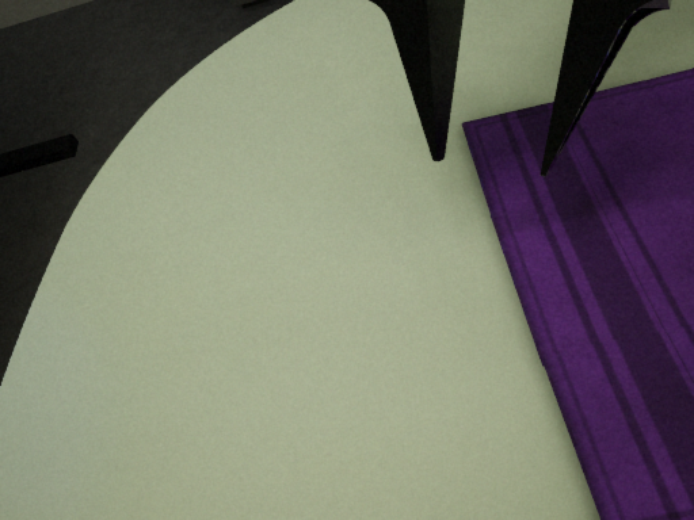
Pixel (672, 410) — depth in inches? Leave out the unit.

9.5

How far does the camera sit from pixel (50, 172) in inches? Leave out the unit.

67.1

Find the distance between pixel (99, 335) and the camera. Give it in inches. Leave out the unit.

13.4

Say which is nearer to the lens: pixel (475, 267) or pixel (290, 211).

pixel (475, 267)

